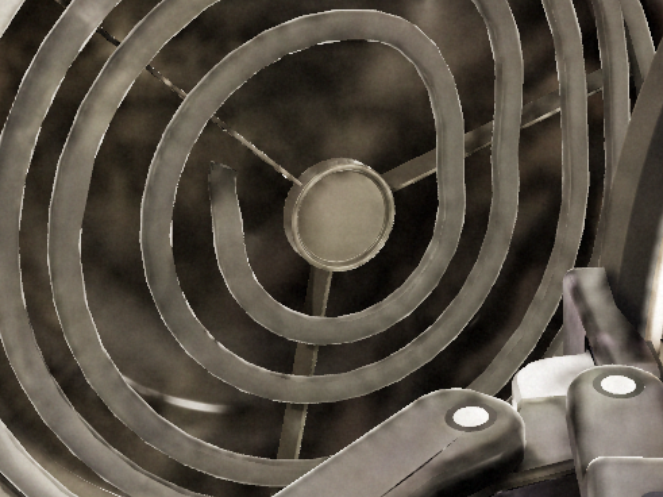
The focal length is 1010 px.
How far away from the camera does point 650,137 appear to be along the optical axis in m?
0.142

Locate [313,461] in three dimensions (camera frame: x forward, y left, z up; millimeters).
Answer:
(268, 5, -56)

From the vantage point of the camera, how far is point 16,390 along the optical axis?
258 mm

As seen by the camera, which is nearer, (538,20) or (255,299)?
(255,299)

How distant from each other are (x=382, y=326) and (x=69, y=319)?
79 millimetres

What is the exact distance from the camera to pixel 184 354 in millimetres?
297

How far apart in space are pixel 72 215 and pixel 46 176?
0.164 feet

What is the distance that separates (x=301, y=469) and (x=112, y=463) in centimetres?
5.0

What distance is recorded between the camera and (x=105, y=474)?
0.243m

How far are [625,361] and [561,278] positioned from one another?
150mm

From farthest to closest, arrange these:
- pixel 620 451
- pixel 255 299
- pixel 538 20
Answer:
pixel 538 20
pixel 255 299
pixel 620 451

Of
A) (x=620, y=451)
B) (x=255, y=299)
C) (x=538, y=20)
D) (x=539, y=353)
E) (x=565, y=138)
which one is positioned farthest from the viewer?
(x=539, y=353)

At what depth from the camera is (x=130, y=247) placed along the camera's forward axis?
0.283 meters

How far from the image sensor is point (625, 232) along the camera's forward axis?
0.145m

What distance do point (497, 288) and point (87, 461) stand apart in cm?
14.4

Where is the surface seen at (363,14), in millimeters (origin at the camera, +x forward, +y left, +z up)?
(233, -7, 54)

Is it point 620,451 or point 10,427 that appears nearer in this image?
point 620,451

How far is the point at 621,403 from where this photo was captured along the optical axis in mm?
117

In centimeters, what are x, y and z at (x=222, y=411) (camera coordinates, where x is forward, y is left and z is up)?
(30.5, 3.3, -4.9)

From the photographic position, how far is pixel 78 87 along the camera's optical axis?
0.262 meters

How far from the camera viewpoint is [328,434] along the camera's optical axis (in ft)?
1.029

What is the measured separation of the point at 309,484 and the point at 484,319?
0.223m

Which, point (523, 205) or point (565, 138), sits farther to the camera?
point (523, 205)
